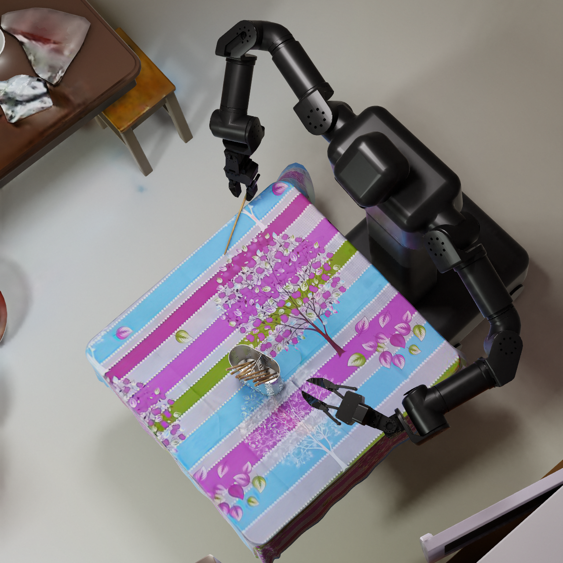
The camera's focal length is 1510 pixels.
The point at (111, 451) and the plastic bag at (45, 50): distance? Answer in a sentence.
The segment joining the point at (111, 451) and the plastic bag at (45, 50) has a length of 1.32 m.
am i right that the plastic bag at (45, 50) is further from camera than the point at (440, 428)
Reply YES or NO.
YES
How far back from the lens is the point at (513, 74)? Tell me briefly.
The point at (513, 74) is at a depth of 5.16 m.
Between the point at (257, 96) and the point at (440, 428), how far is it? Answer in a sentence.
The distance of the point at (440, 428) from the point at (257, 96) is about 1.87 m.
